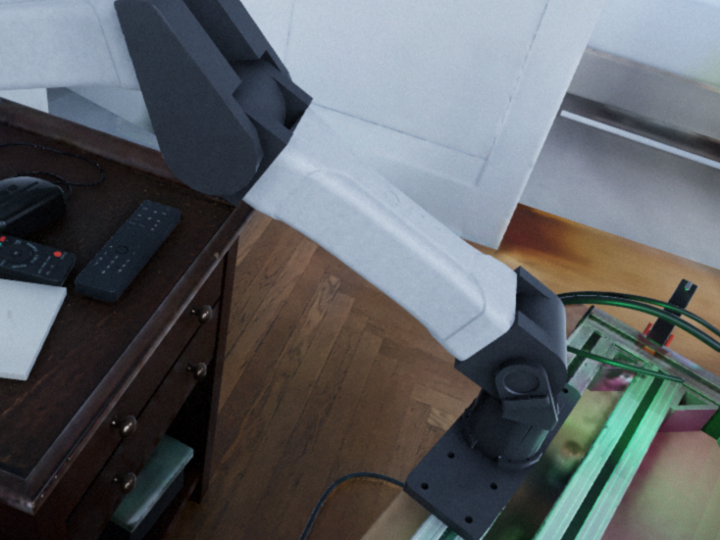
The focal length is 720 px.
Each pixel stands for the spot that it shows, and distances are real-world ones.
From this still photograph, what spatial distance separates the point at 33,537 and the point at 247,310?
3.661 feet

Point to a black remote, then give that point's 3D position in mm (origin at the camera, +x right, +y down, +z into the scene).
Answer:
[46, 271], at (-332, 2, 750)

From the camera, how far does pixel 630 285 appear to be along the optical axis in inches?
84.83

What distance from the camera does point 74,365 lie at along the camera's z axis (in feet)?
2.268

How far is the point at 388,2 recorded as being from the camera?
181.8cm

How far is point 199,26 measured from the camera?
416mm

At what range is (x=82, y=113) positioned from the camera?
223.5cm

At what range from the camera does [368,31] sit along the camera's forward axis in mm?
1875

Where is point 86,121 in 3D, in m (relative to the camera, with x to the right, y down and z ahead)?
(-0.843, -0.460, 2.207)

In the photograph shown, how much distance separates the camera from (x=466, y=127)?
77.01 inches

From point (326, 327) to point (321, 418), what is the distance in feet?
0.915

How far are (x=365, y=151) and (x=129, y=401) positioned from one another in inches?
55.72

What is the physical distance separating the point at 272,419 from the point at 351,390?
205mm

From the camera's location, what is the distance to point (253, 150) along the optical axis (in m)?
0.428

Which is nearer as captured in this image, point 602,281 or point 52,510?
point 52,510

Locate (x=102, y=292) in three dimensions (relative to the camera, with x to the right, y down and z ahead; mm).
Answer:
(-274, 24, 755)

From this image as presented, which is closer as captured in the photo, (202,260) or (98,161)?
(202,260)

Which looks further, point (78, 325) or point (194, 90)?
point (78, 325)
